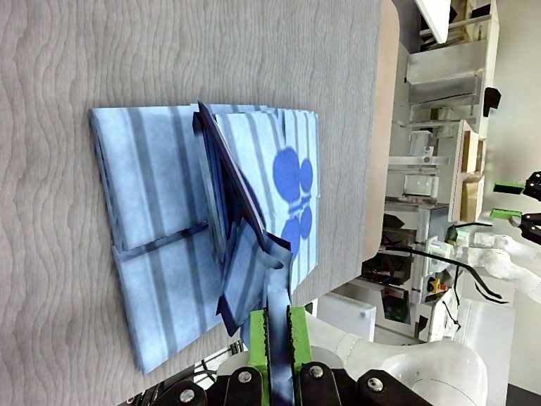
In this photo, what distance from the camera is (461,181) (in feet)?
5.87

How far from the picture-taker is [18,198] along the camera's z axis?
145mm

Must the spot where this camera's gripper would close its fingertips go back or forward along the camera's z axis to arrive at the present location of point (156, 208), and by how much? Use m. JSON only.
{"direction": "forward", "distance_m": 0.039}

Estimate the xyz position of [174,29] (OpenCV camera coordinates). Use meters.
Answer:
(-0.062, -0.112, 0.197)

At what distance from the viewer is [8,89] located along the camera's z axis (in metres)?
0.14

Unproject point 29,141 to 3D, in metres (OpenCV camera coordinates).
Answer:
(-0.115, -0.029, 0.146)

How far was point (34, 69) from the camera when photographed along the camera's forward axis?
0.475 feet

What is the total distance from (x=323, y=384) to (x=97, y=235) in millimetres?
143

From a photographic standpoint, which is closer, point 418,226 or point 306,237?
point 306,237

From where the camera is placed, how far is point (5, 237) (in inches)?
5.62

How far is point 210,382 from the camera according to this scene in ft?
1.90

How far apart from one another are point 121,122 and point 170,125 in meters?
0.03

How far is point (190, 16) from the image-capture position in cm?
20.6

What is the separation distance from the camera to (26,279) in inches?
5.91

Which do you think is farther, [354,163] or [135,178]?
[354,163]

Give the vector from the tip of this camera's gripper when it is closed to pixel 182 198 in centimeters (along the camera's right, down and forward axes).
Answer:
(-6.2, -6.3, 5.3)

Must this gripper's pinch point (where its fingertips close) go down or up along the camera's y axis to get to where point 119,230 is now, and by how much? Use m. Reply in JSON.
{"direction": "up", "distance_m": 0.044}

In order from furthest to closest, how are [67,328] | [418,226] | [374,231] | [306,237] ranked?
[418,226] > [374,231] > [306,237] > [67,328]

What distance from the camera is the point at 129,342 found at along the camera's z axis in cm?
19.4

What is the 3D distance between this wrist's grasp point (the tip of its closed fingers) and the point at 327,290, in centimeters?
26.2

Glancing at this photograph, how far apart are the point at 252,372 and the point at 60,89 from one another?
0.523ft

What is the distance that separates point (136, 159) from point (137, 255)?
0.188ft

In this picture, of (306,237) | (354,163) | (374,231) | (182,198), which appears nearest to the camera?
(182,198)

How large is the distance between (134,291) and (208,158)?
95 millimetres

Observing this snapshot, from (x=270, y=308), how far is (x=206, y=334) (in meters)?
0.12

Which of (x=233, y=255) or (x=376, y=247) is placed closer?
(x=233, y=255)

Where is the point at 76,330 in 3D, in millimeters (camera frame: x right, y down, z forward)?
(-108, 71, 170)
